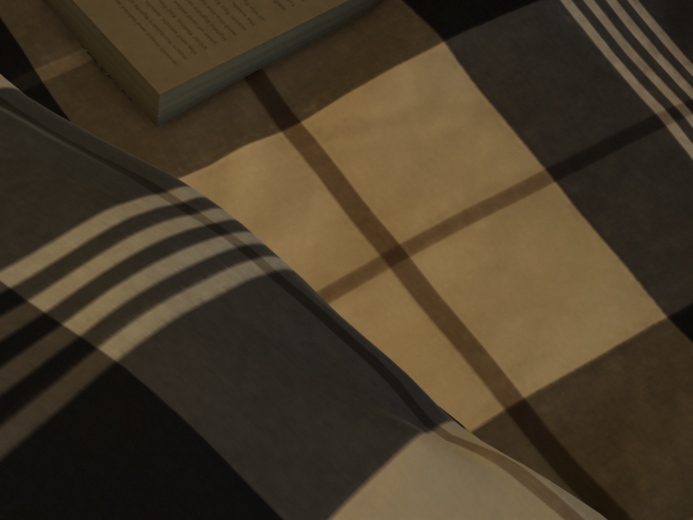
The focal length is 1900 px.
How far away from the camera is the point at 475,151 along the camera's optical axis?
77.4 cm

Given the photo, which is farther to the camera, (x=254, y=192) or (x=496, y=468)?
(x=254, y=192)

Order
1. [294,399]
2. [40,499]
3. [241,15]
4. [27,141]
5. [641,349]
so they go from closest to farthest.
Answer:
[40,499], [294,399], [27,141], [641,349], [241,15]

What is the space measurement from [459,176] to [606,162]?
0.208 ft

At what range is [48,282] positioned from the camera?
45.3 cm

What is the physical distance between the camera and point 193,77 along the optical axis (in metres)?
0.762

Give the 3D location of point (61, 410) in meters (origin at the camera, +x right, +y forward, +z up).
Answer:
(-0.063, 0.423, -0.033)

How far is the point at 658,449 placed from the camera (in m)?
0.701

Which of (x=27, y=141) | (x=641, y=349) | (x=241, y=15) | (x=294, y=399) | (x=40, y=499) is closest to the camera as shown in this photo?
(x=40, y=499)

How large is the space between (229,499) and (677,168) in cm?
40.7

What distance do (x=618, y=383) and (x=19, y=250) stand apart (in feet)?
1.060

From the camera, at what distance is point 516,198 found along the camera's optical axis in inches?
30.08

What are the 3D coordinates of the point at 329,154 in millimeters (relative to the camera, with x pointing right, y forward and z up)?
(-7, 769, 43)

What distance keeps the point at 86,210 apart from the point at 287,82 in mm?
317

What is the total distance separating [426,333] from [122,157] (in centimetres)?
22.7

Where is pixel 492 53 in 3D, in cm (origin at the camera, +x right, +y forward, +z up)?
(6.1, 80.1, 8.7)

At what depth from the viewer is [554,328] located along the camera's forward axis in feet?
2.402

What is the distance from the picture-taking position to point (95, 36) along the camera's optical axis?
77.8cm

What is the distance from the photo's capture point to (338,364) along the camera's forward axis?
1.580 ft

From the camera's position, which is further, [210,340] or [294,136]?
[294,136]

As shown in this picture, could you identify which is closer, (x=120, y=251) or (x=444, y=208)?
(x=120, y=251)

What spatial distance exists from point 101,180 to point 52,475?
111 mm

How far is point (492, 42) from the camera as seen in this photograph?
2.637 feet
